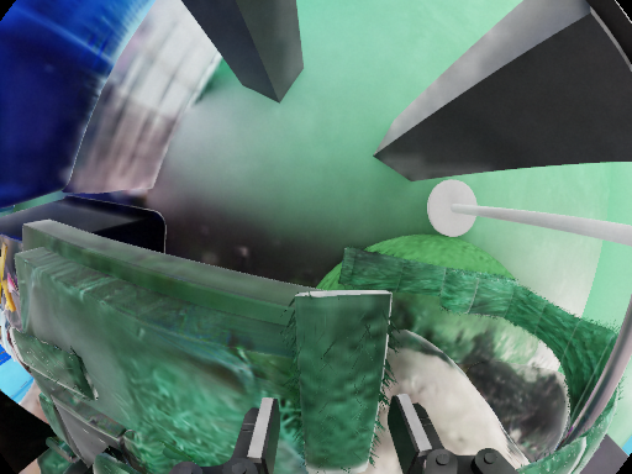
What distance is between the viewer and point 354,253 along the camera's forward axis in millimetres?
757

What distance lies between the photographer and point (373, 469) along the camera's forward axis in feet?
1.07

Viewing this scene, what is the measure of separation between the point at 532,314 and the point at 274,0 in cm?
96.5

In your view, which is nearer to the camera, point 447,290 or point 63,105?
point 63,105

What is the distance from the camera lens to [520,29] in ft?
0.45

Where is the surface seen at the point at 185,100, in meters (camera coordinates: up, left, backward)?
(0.433, 0.413, -0.688)

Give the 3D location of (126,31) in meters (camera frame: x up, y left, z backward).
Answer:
(0.416, 0.384, -0.317)

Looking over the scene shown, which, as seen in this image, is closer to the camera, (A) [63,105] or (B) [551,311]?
(A) [63,105]

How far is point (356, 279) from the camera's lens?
0.77 metres

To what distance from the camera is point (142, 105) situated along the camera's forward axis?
521mm

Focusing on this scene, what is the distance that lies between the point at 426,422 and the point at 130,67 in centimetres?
73.5

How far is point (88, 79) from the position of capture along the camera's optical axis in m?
0.30

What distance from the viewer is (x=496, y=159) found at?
1.012ft

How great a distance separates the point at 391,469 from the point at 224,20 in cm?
82.3

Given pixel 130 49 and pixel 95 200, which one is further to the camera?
pixel 95 200

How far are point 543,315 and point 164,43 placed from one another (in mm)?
1220

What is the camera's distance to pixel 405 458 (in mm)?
77
